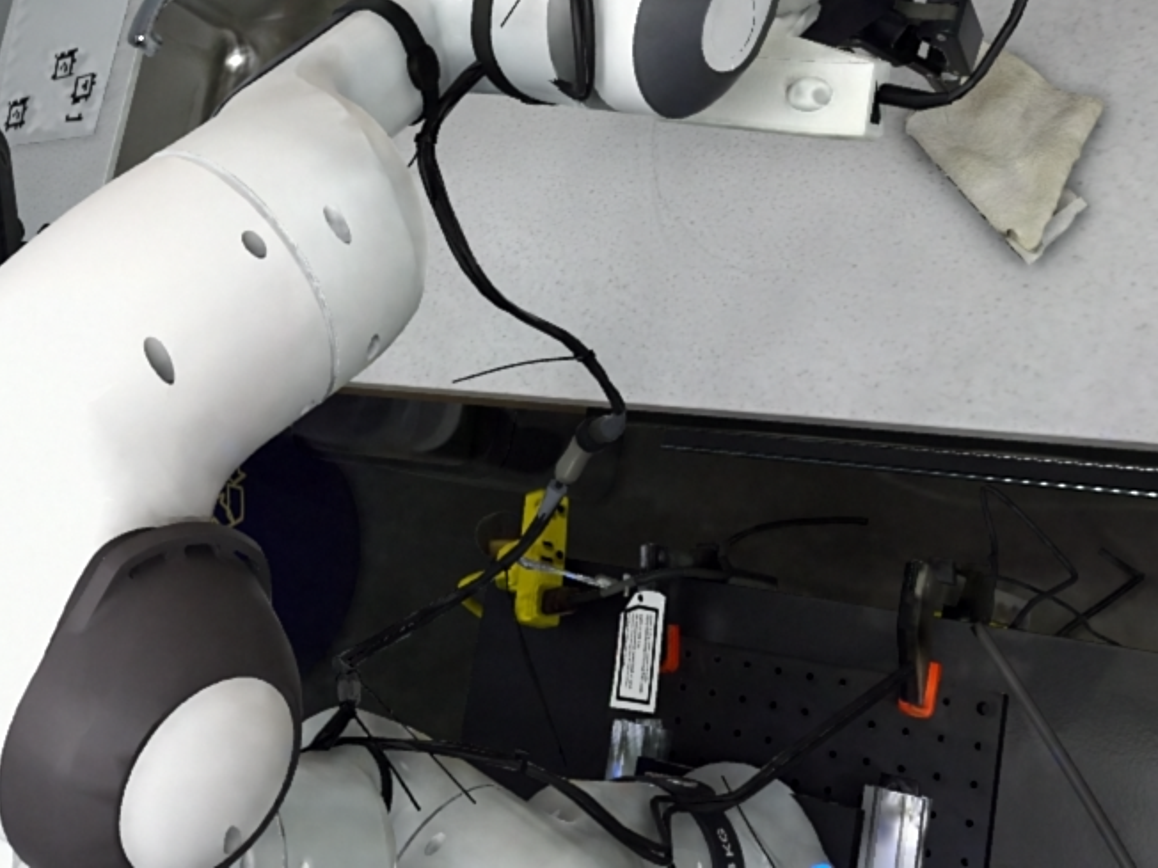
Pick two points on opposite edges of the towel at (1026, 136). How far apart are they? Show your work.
Physical size ≈ 10.2 cm
Opposite edges: (962, 196), (1075, 92)
Size in the image = √((1075 − 962)² + (196 − 92)²) = 154 px
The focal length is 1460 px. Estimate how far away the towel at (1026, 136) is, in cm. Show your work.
Distance = focal length × physical size ÷ size in the image = 1460 × 10.2 ÷ 154 = 96.7 cm
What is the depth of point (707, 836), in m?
0.891
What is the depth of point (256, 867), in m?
0.569
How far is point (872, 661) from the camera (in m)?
1.047
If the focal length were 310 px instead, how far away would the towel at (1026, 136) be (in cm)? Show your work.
Distance = focal length × physical size ÷ size in the image = 310 × 10.2 ÷ 154 = 20.5 cm
